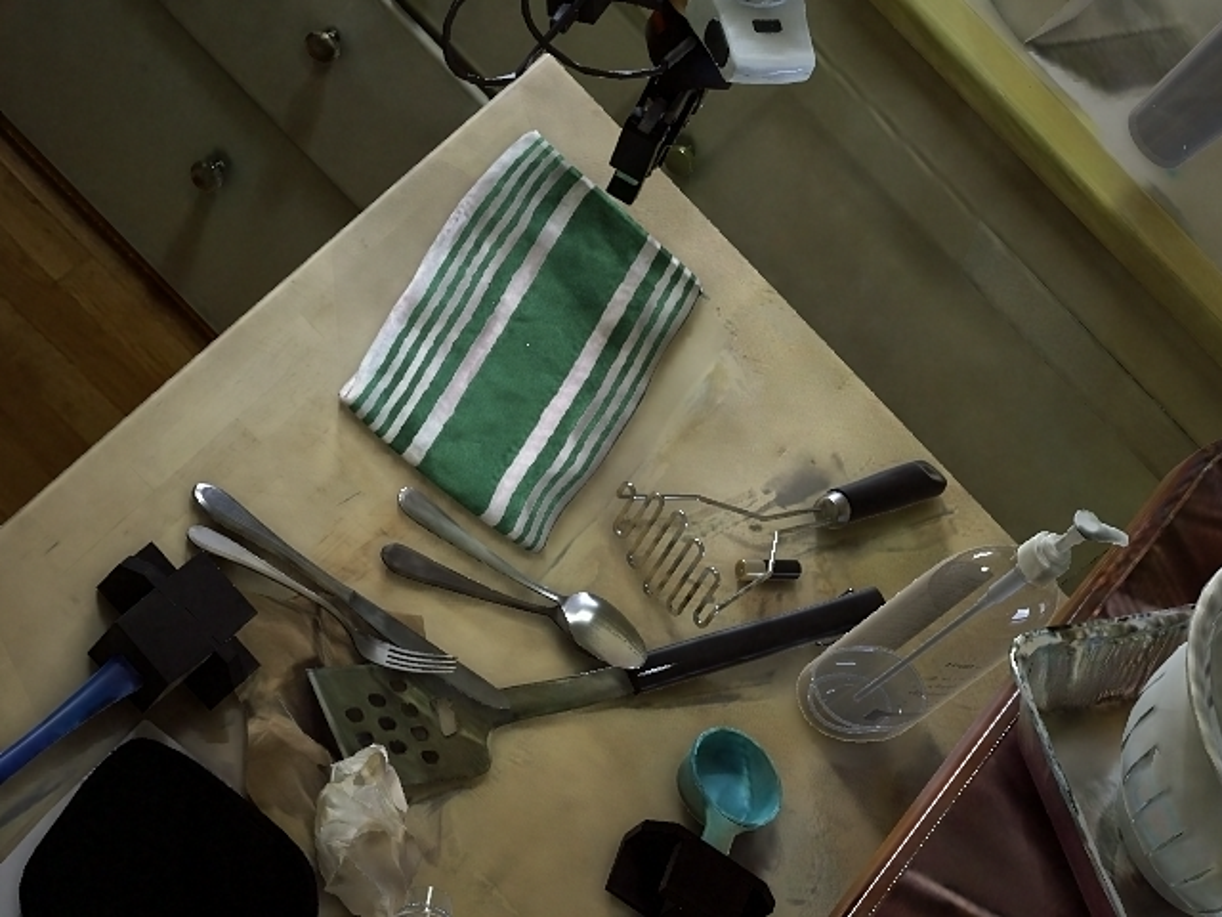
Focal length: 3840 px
Verify: width of the green striped towel at (535, 405) > 0.079 m?
=> yes
